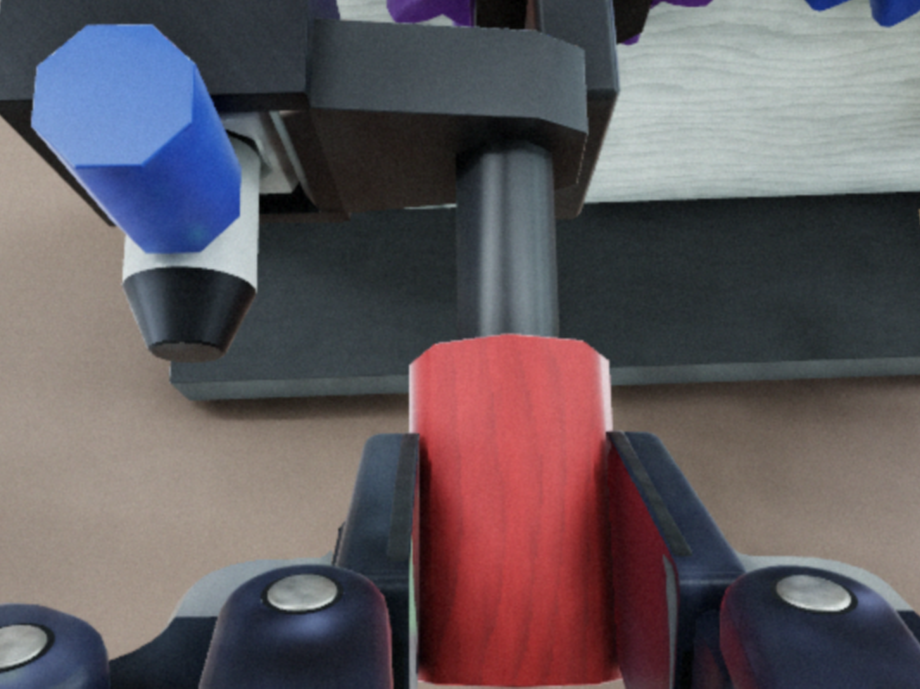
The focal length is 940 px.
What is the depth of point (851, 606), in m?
0.064
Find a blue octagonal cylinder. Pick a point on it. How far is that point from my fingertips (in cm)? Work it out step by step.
Where the fingertips would meet: at (510, 515), depth: about 11.2 cm
Blue octagonal cylinder: at (180, 149), depth: about 9.0 cm
Forward = object depth - fingertip depth = 9.0 - 11.2 = -2.2 cm
Right of the fingertips: about -3.3 cm
Down from the fingertips: about -3.9 cm
Distance = sqrt(forward^2 + right^2 + down^2) = sqrt((-2.2)^2 + (-3.3)^2 + (-3.9)^2) = 5.6 cm
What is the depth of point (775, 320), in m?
0.263
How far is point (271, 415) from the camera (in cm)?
27.7
